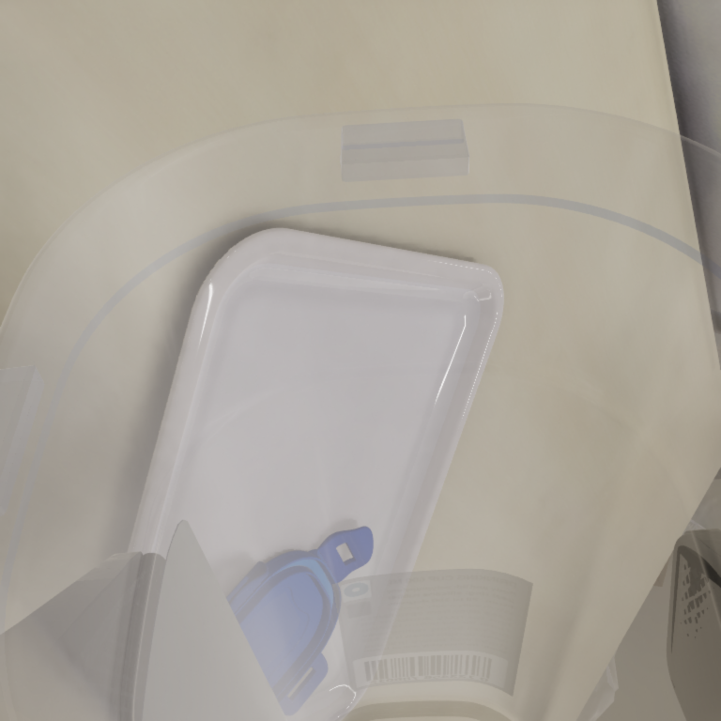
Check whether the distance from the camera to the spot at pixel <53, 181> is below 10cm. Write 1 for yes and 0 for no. 0
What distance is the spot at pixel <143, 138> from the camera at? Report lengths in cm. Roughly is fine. 24
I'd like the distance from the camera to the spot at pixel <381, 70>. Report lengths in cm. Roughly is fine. 30
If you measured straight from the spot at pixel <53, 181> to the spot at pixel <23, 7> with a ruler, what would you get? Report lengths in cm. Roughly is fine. 4
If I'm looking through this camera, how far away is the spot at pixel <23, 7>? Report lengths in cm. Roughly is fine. 20
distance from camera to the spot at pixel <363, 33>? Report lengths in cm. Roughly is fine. 29
